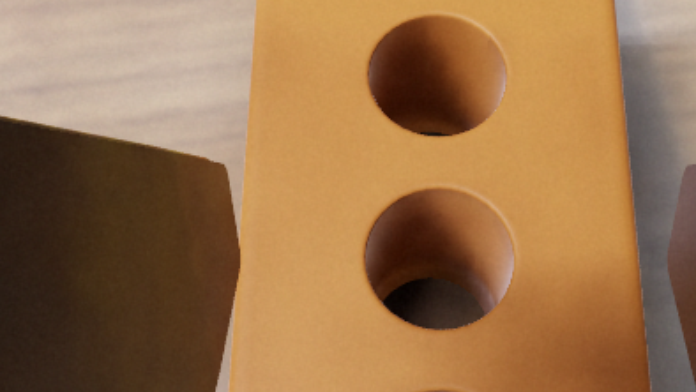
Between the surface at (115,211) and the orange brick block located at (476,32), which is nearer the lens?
the surface at (115,211)
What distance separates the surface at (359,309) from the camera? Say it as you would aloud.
one hundred forty millimetres
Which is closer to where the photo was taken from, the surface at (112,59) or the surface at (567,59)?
the surface at (567,59)
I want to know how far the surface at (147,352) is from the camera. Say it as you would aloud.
sixty-nine millimetres
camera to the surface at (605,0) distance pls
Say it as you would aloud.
one hundred fifty-seven millimetres
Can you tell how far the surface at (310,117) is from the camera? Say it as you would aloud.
one hundred fifty-one millimetres
